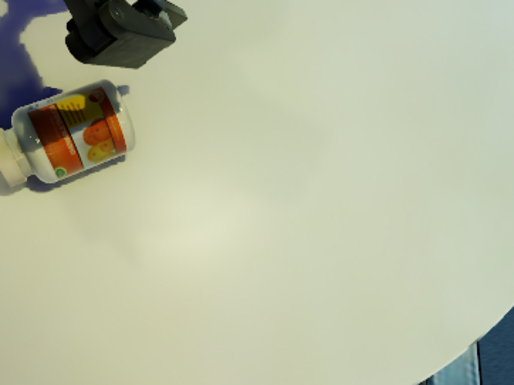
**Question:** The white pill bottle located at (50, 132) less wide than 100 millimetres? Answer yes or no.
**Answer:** yes

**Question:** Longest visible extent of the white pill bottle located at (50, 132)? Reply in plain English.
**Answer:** close to 83 millimetres

